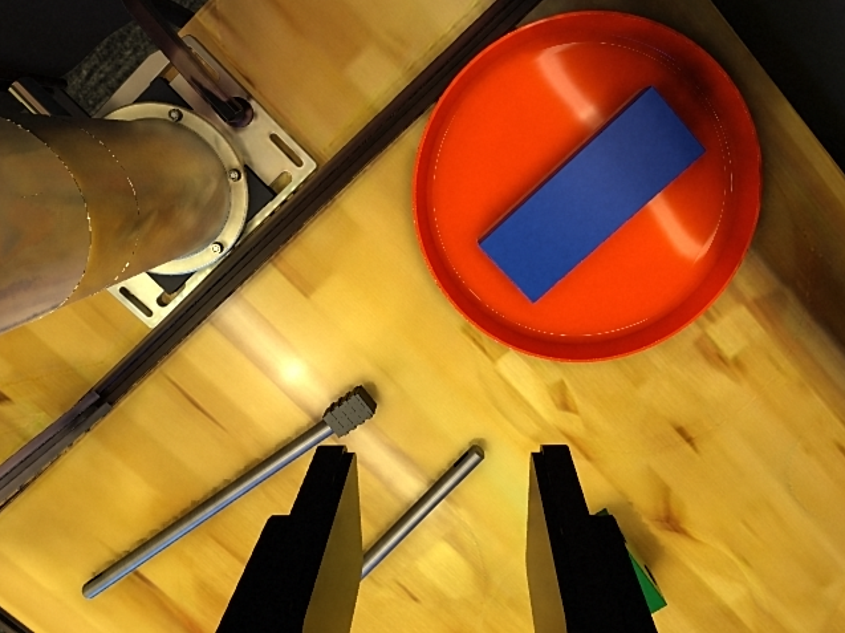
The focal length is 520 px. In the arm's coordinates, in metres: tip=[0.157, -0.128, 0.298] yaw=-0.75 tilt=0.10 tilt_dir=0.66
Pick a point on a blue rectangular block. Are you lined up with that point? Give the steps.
Blue rectangular block: pixel (557, 206)
Going straight down, the gripper lands at: (450, 245)
Offset right in the image ~ 0.076 m
Offset up in the image ~ 0.033 m
Image right, in the arm's axes = (cos(yaw), sin(yaw)) = (cos(-0.75), sin(-0.75)) = (0.732, -0.682)
Image up, in the arm's axes = (-sin(yaw), cos(yaw)) = (0.682, 0.732)
Move = offset right * image right + offset up * image up = 0.076 * (0.732, -0.682) + 0.033 * (0.682, 0.732) = (0.078, -0.028) m
New position = tip + move = (0.157, -0.128) + (0.078, -0.028) = (0.235, -0.156) m
Length of the move = sqrt(0.078**2 + (-0.028)**2) = 0.083 m
Lined up (within 0.02 m)? 0.083 >= 0.02, so no
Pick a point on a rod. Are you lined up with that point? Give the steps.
Rod: pixel (433, 499)
Going straight down, the gripper lands at: (450, 245)
Offset right in the image ~ -0.015 m
Offset up in the image ~ -0.210 m
Image right, in the arm's axes = (cos(yaw), sin(yaw)) = (cos(-0.75), sin(-0.75)) = (0.732, -0.682)
Image up, in the arm's axes = (-sin(yaw), cos(yaw)) = (0.682, 0.732)
Move = offset right * image right + offset up * image up = -0.015 * (0.732, -0.682) + (-0.210) * (0.682, 0.732) = (-0.154, -0.143) m
New position = tip + move = (0.157, -0.128) + (-0.154, -0.143) = (0.003, -0.271) m
Length of the move = sqrt((-0.154)**2 + (-0.143)**2) = 0.210 m
Lined up (within 0.02 m)? 0.210 >= 0.02, so no
